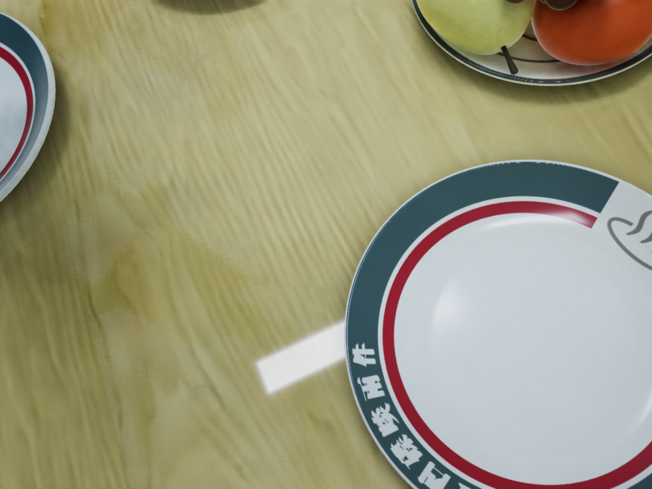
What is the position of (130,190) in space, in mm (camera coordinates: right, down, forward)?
(-130, -36, 382)

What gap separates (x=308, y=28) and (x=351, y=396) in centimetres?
25.7

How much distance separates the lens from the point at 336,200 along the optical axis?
35.9cm

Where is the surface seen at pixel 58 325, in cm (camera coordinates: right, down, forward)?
(-16.4, 5.0, 35.3)

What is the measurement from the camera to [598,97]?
362 mm

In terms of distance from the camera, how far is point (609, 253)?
12.51 inches

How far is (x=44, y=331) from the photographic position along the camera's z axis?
0.353 metres

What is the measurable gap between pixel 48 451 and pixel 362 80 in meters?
0.298

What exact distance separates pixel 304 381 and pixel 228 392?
0.143 ft

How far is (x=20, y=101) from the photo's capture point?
1.354 ft

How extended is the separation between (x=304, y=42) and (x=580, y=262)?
0.235 metres

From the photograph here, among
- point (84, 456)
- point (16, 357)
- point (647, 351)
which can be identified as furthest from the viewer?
point (16, 357)

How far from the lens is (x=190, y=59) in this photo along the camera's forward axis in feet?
1.364

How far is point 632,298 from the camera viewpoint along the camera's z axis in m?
0.309

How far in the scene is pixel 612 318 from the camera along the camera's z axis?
30.7 centimetres

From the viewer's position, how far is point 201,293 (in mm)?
349

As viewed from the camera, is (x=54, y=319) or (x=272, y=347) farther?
(x=54, y=319)

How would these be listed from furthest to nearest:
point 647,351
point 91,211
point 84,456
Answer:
point 91,211 > point 84,456 > point 647,351

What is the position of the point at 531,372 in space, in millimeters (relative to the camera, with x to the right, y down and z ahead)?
(108, 67, 302)

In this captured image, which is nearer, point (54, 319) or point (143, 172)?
point (54, 319)

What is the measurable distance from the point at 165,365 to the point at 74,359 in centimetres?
5.8

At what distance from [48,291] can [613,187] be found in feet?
1.119
